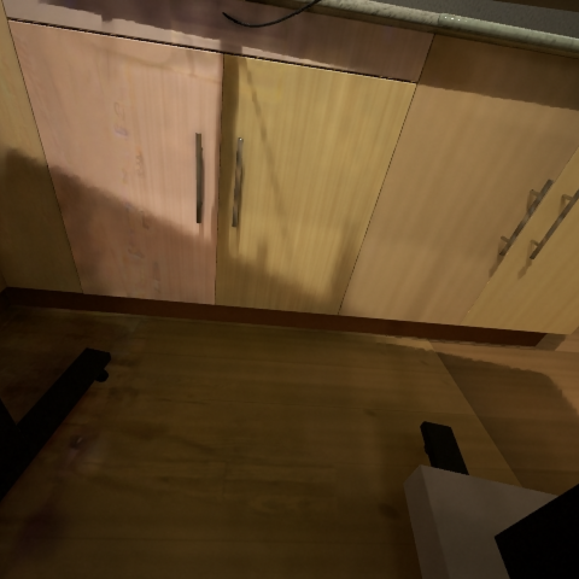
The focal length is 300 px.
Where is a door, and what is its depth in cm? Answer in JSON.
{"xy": [146, 183], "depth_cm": 73.7}
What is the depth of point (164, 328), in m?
1.02
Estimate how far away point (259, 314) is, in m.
1.07
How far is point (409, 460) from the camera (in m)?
0.76
